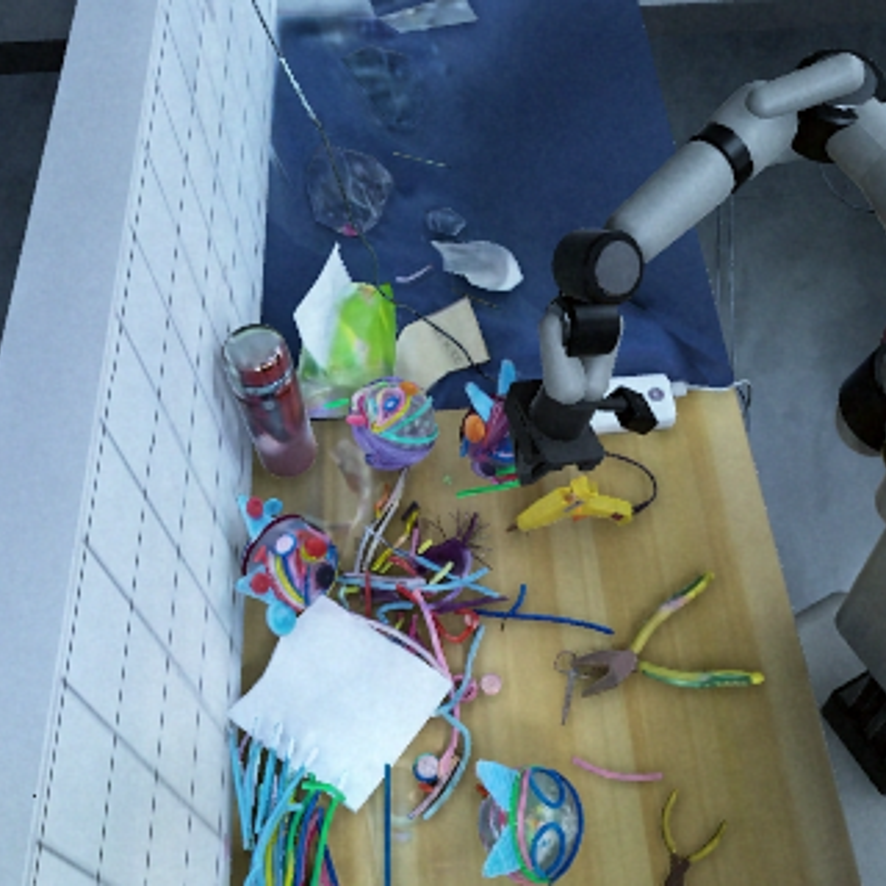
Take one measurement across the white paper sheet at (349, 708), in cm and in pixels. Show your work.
Real span ≈ 17.0 cm
Edge pixels: (274, 653), (403, 748)
Span in the image = √((403 - 274)² + (748 - 653)²) = 160 px
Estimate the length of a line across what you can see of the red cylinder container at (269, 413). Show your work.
Real span ≈ 6.5 cm
Edge pixels: (252, 437), (306, 416)
Span in the image = √((306 - 252)² + (437 - 416)²) = 58 px
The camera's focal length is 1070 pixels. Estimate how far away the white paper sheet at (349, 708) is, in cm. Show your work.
Depth = focal length × real span / span in the image = 1070 × 17.0 / 160 = 113.7 cm
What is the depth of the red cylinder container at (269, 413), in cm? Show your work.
Depth = focal length × real span / span in the image = 1070 × 6.5 / 58 = 119.9 cm
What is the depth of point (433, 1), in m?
1.82
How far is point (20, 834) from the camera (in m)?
0.61
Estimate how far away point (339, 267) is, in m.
1.36
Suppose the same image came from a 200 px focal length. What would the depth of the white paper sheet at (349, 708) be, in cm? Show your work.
Depth = focal length × real span / span in the image = 200 × 17.0 / 160 = 21.2 cm
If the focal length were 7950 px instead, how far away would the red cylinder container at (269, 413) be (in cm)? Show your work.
Depth = focal length × real span / span in the image = 7950 × 6.5 / 58 = 890.9 cm
